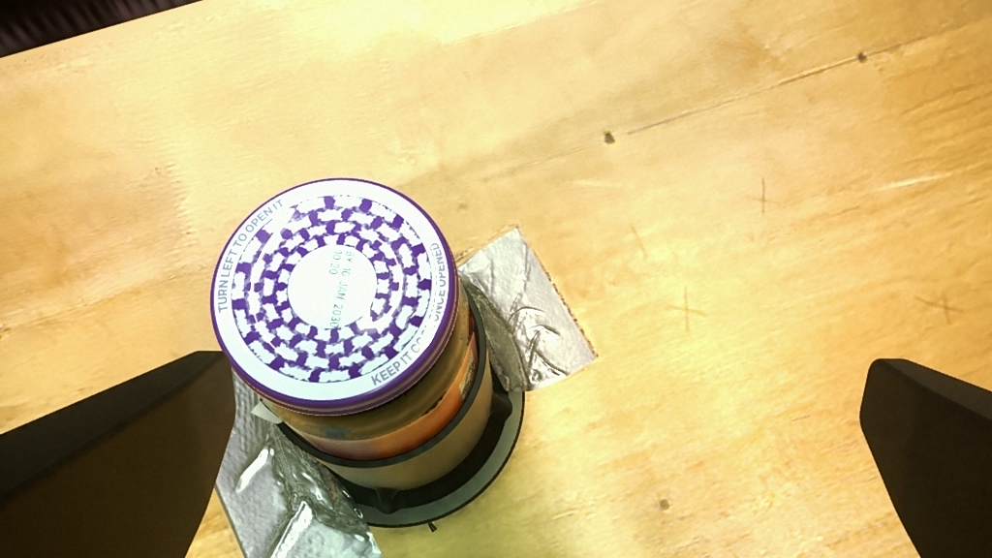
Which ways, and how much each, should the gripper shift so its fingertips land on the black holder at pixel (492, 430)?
left 0.9 centimeters, down 12.2 centimeters, forward 18.2 centimeters
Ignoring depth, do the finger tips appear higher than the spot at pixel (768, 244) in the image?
no
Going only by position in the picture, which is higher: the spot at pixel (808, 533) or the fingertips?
the fingertips
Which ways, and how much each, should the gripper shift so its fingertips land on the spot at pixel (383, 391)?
left 3.6 centimeters, down 4.7 centimeters, forward 8.1 centimeters
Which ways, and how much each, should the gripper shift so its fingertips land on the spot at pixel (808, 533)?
right 11.5 centimeters, down 15.5 centimeters, forward 15.9 centimeters
